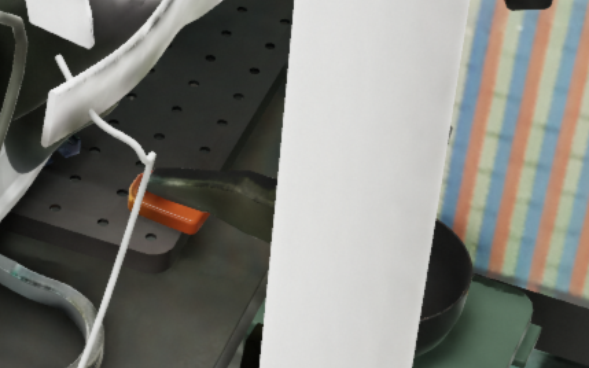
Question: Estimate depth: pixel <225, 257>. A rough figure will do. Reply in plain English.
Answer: The camera is separated from pixel <225, 257> by 121 centimetres.

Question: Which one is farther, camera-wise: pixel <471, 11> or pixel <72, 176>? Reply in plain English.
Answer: When pixel <471, 11> and pixel <72, 176> are compared by camera distance, the farther is pixel <471, 11>.

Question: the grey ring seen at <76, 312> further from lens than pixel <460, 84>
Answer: No

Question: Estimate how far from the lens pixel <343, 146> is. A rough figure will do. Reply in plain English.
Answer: Judging by eye, pixel <343, 146> is 46 centimetres from the camera.

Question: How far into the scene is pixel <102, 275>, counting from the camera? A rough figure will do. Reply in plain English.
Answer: The distance between the lens and pixel <102, 275> is 119 centimetres.

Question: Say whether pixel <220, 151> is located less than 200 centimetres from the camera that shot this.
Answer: Yes

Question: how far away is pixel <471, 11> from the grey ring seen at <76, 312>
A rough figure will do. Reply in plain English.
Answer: The distance separating the grey ring seen at <76, 312> and pixel <471, 11> is roughly 110 centimetres.

